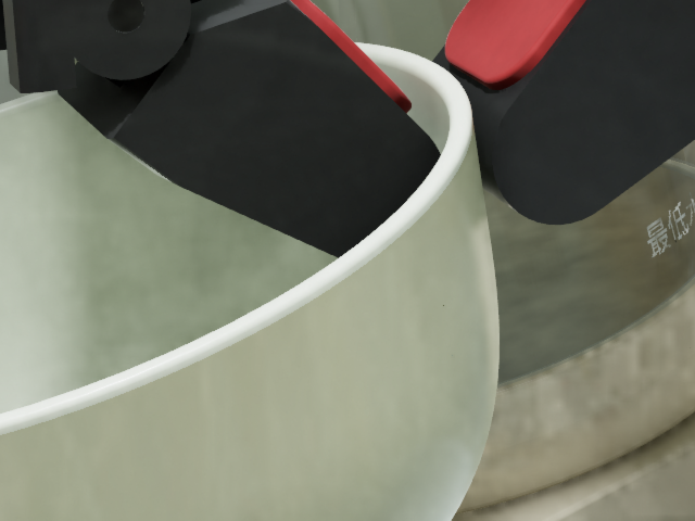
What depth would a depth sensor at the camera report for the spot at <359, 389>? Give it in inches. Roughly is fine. 19 in
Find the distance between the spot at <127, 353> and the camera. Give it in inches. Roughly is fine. 24 in
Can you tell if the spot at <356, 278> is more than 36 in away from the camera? no
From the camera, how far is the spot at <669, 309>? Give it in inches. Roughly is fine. 28 in
